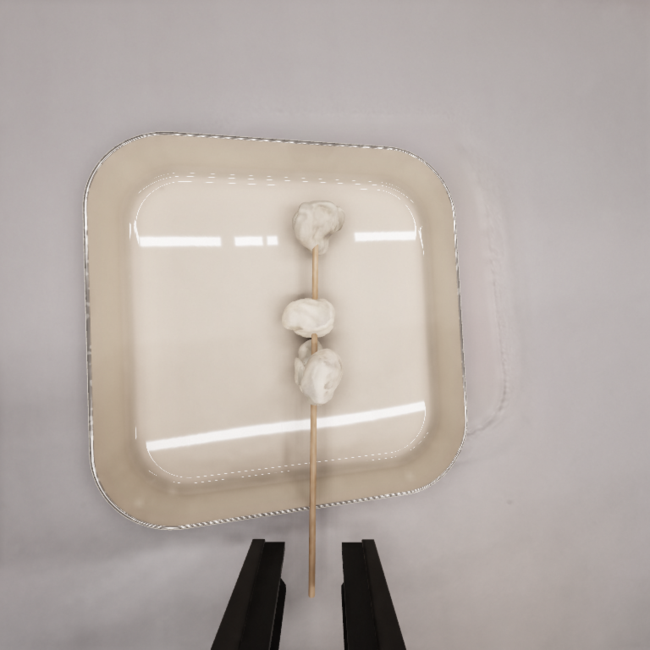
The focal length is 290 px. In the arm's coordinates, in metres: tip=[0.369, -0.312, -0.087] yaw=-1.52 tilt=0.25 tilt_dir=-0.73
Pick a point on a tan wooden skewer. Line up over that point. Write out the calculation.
Tan wooden skewer: pixel (312, 549)
Where the gripper would land: (311, 562)
Gap right in the picture ≈ 0.000 m
Gap up in the picture ≈ 0.005 m
Picture right, in the arm's axes = (cos(yaw), sin(yaw)) = (cos(-1.52), sin(-1.52)) = (0.051, -0.999)
Picture up, in the arm's axes = (-sin(yaw), cos(yaw)) = (0.999, 0.051)
Move = gap right × picture right + gap up × picture up = 0.000 × (0.051, -0.999) + 0.005 × (0.999, 0.051) = (0.005, 0.000) m
Target = tip + move = (0.369, -0.312) + (0.005, 0.000) = (0.374, -0.312) m
Distance to move = √(0.005² + 0.000²) = 0.005 m
Lined up before moving (within 0.02 m)? 0.005 < 0.02, so yes
